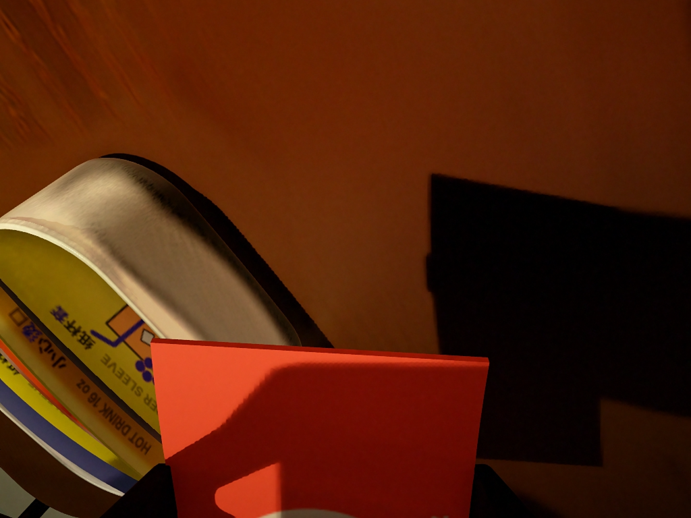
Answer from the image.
Of the two, point (x=245, y=88) and point (x=488, y=75), the farther is point (x=245, y=88).
Of the two, point (x=357, y=90) and point (x=55, y=138), the farther is point (x=55, y=138).
The distance of point (x=333, y=246) from the white dish located at (x=144, y=220) is about 0.062 m.
In this image, the depth of point (x=259, y=201) is roughly 0.227 m.
The white dish located at (x=144, y=220) is at a depth of 0.214 m.
The distance of point (x=149, y=61) from point (x=488, y=75) is about 0.105 m.
By my estimate, point (x=149, y=61) is 0.207 m from the camera.
Going straight from point (x=55, y=138) to point (x=357, y=90) covers 0.122 m.
